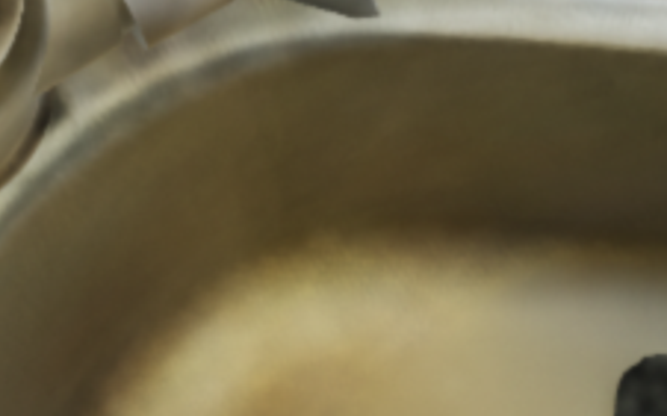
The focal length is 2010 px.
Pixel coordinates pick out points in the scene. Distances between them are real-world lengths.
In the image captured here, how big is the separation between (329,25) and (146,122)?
45 mm

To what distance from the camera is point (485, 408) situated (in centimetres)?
60.5

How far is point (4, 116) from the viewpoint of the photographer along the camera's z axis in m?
0.35

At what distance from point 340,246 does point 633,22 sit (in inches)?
6.94

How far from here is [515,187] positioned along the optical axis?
1.803ft

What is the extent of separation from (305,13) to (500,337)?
0.20m

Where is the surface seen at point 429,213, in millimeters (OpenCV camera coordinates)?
(27, 2, 578)

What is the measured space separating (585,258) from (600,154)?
0.08 metres

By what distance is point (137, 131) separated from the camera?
0.44 meters

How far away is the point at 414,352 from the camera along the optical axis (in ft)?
1.99

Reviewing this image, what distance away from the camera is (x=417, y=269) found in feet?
1.97

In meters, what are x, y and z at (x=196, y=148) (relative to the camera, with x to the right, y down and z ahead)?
(-0.032, -0.014, 0.471)

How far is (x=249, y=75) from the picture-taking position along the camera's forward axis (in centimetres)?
44.2

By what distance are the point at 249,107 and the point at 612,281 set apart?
17.8 centimetres

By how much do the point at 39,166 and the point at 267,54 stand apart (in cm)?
5.5

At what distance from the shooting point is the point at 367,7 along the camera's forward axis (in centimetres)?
35.4

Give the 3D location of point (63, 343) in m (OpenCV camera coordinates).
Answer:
(-0.071, 0.035, 0.524)

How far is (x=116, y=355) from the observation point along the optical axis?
57.6 cm
